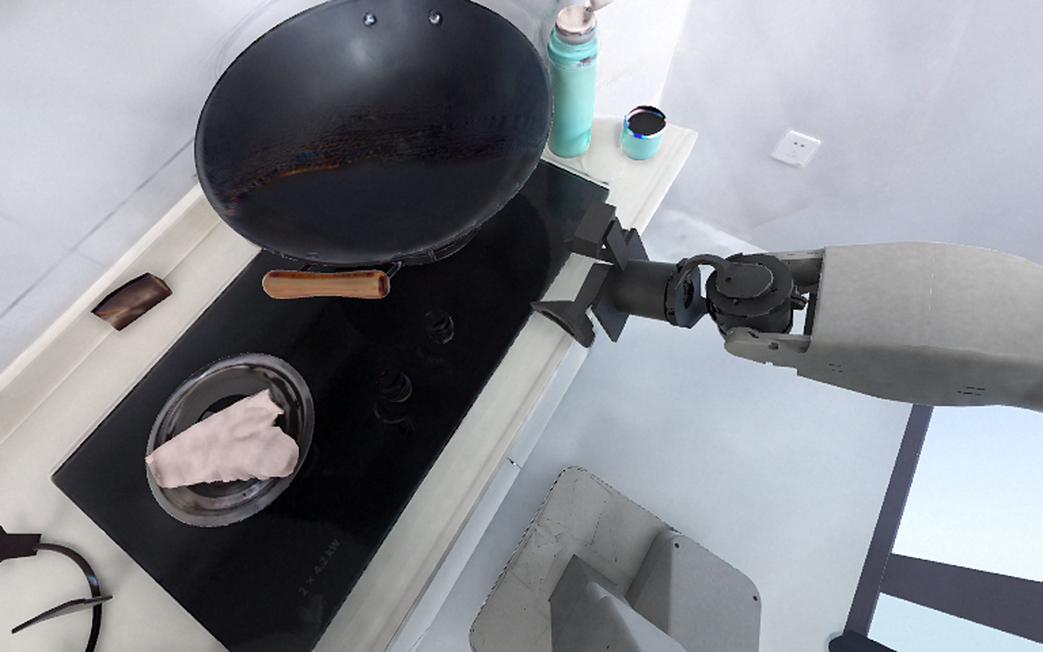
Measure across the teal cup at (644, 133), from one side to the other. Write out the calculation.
Actual size ≈ 6.1 cm
Edges: (622, 126), (661, 139)
Size in pixels = √((661 − 622)² + (139 − 126)²) = 41 px
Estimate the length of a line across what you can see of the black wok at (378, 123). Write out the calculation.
Actual size ≈ 42.4 cm
Edges: (235, 230), (513, 24)
Size in pixels = √((513 − 235)² + (230 − 24)²) = 346 px
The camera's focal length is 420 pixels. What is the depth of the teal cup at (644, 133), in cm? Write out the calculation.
Depth = focal length × actual size ÷ size in pixels = 420 × 6.1 ÷ 41 = 62.5 cm
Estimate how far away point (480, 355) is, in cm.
55.9
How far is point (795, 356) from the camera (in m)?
0.324
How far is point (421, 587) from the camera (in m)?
0.468
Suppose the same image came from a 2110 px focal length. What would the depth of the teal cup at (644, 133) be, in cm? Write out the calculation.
Depth = focal length × actual size ÷ size in pixels = 2110 × 6.1 ÷ 41 = 313.9 cm
